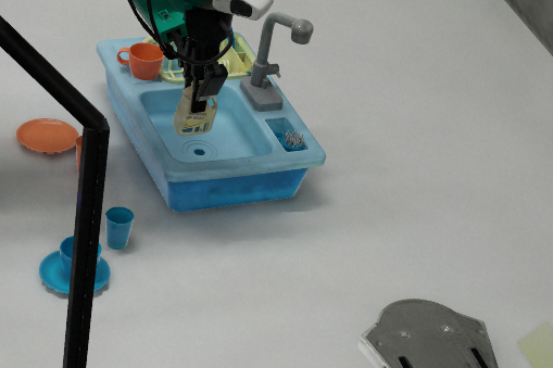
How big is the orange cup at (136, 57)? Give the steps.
Actual span ≈ 7.3 cm
Edge pixels: (118, 50), (160, 67)
Apparent span = sqrt((160 - 118)^2 + (67 - 50)^2) = 45 px
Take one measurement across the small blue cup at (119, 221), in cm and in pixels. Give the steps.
Actual span ≈ 6.3 cm
Edge pixels: (119, 206), (119, 249)
Apparent span = 249 - 206 = 43 px
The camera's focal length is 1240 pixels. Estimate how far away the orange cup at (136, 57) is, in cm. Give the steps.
Depth = focal length * actual span / apparent span = 1240 * 7.3 / 45 = 201.2 cm
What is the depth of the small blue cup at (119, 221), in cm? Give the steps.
Depth = focal length * actual span / apparent span = 1240 * 6.3 / 43 = 181.7 cm
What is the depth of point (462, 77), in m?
2.415
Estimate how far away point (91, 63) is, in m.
2.217
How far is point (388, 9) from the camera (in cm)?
259.4
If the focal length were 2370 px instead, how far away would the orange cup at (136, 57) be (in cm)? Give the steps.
Depth = focal length * actual span / apparent span = 2370 * 7.3 / 45 = 384.5 cm
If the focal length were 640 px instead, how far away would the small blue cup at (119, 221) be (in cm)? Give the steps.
Depth = focal length * actual span / apparent span = 640 * 6.3 / 43 = 93.8 cm
